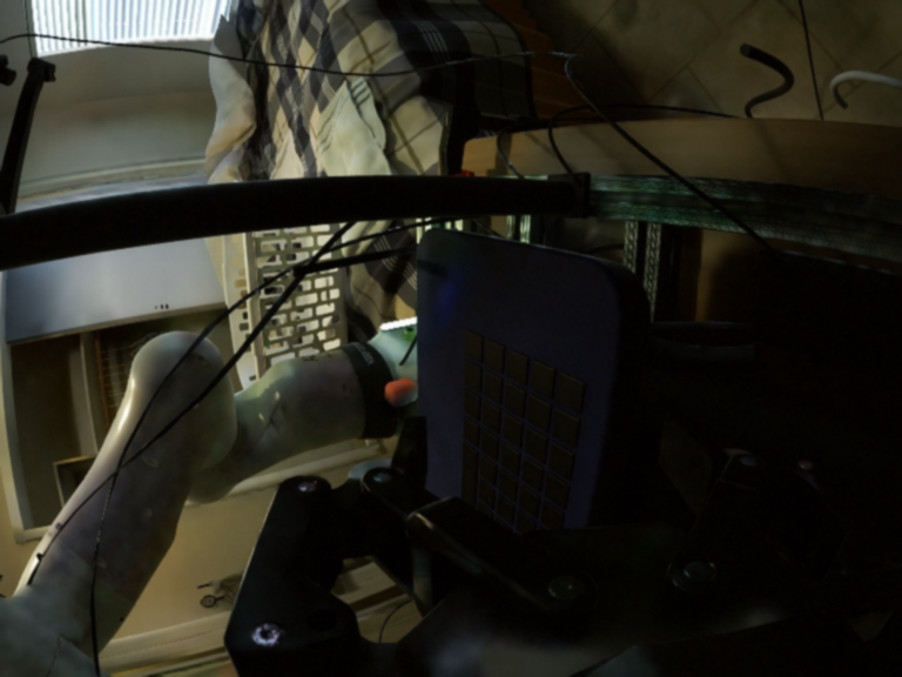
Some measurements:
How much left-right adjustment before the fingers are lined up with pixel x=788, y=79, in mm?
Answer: right: 148
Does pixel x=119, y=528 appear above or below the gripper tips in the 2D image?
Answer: below
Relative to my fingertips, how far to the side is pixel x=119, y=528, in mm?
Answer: left: 330
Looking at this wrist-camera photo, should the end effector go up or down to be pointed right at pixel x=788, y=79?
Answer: up
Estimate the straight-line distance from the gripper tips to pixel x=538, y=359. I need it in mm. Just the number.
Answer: 62
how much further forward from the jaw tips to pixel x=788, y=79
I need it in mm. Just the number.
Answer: 60
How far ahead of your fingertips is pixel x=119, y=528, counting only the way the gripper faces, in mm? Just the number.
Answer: 96
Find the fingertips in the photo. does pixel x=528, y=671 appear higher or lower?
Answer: lower
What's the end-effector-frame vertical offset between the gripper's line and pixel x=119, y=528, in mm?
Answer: down: 167
